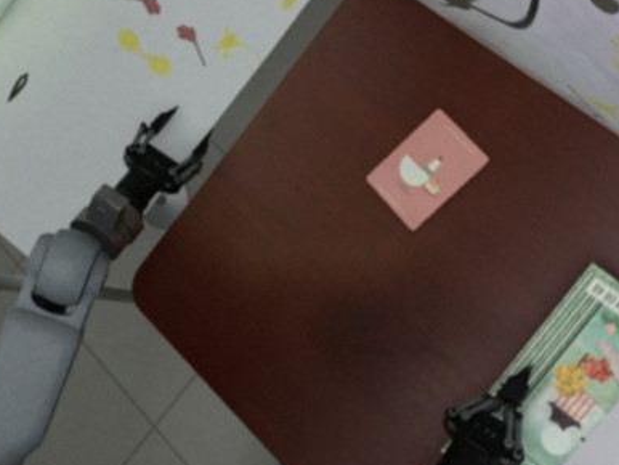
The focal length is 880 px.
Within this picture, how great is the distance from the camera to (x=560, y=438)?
103.6 centimetres

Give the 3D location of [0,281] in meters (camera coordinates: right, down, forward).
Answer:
(-0.417, 0.066, 1.176)

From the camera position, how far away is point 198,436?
2.058 meters

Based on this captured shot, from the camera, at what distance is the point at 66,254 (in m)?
1.061

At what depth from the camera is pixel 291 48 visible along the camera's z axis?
2.095m

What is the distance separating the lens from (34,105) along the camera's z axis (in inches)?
51.09

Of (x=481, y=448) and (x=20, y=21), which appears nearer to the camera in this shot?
(x=481, y=448)

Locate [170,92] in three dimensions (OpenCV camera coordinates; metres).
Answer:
(-0.202, -0.204, 1.264)

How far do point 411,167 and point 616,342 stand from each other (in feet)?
1.068

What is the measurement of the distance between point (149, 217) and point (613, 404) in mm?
1389

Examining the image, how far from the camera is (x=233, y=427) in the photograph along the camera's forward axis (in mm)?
2027

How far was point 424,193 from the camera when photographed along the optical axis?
1.145m

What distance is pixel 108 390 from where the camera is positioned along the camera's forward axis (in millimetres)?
2169

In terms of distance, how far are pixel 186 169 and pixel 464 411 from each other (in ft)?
1.677

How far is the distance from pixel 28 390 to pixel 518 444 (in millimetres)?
567

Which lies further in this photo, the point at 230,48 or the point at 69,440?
the point at 69,440
